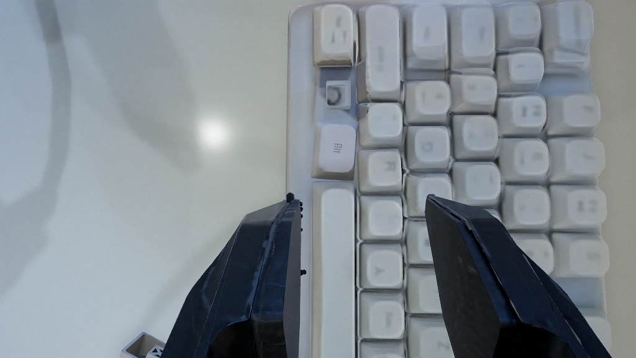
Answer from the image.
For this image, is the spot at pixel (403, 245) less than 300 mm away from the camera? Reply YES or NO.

YES.

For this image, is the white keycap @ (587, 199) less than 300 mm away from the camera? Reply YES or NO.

YES.

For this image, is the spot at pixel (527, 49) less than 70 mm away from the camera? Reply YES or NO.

NO.

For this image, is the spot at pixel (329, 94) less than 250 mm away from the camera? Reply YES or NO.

YES.

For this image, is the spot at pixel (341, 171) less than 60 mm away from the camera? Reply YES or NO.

NO.

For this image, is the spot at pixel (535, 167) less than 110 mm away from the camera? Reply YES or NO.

NO.

